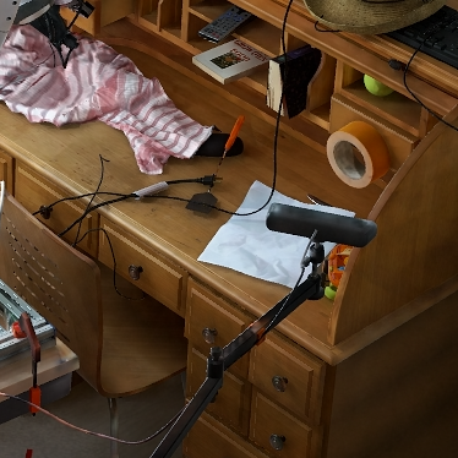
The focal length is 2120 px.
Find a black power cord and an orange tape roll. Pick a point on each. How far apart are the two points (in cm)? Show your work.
Black power cord: pixel (148, 191), depth ≈ 415.5 cm
Orange tape roll: pixel (365, 134), depth ≈ 395.2 cm
Difference across the image ≈ 40.8 cm
Depth difference = 415.5 - 395.2 = 20.3 cm
Total distance = √(difference across the image² + depth difference²) = √(40.8² + 20.3²) = 45.6 cm
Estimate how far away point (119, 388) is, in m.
4.276
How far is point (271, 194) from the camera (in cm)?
407.2
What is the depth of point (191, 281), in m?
4.019
